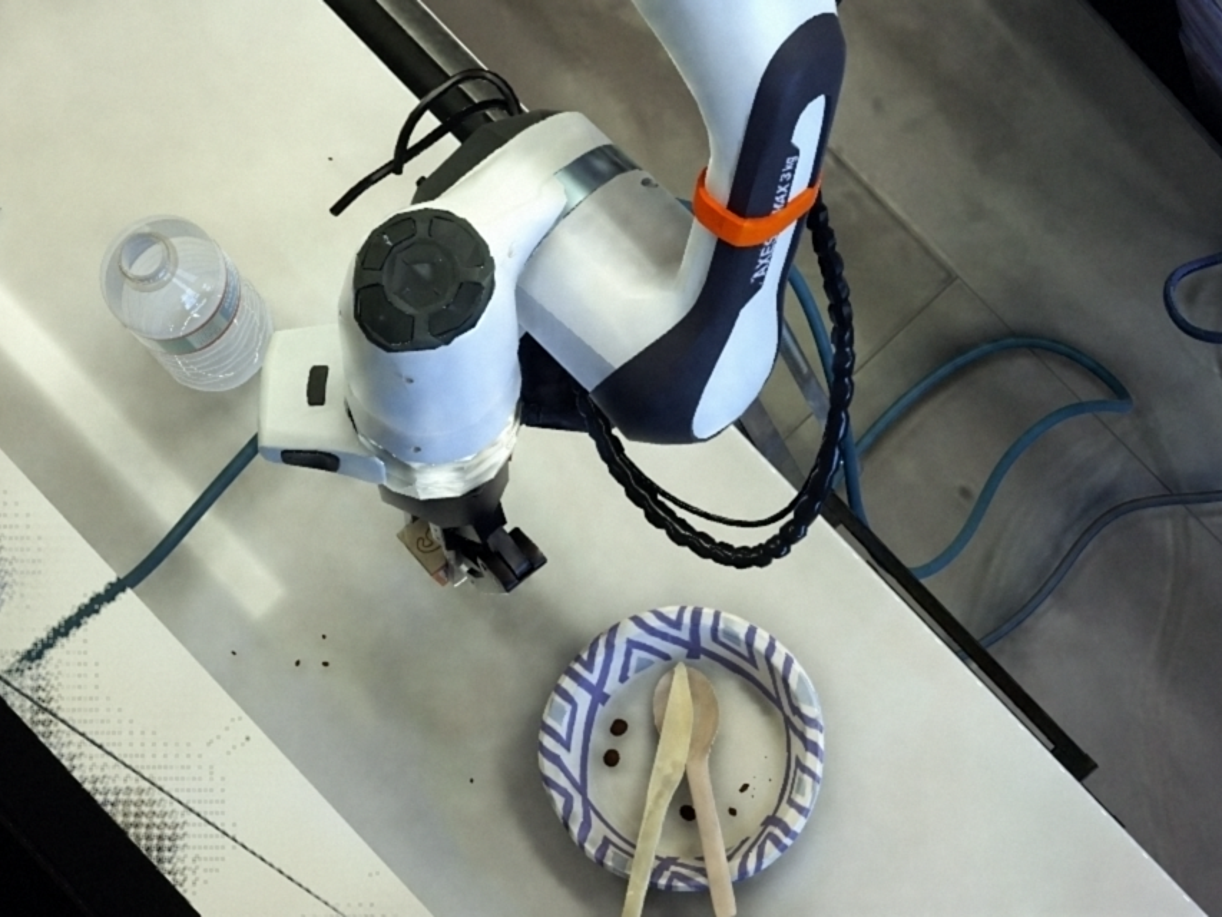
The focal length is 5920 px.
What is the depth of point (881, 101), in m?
4.09
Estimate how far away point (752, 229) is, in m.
2.76
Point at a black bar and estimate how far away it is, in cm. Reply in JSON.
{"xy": [1072, 752], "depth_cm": 321.8}
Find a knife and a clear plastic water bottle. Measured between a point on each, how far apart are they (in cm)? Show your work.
Knife: pixel (672, 750), depth: about 310.8 cm
Clear plastic water bottle: pixel (192, 303), depth: about 306.0 cm
Difference across the image: about 34.1 cm
Depth difference = 310.8 - 306.0 = 4.8 cm
Total distance = sqrt(difference across the image^2 + depth difference^2) = sqrt(34.1^2 + 4.8^2) = 34.4 cm
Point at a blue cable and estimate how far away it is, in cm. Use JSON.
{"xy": [1112, 383], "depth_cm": 401.4}
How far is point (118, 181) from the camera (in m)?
3.25
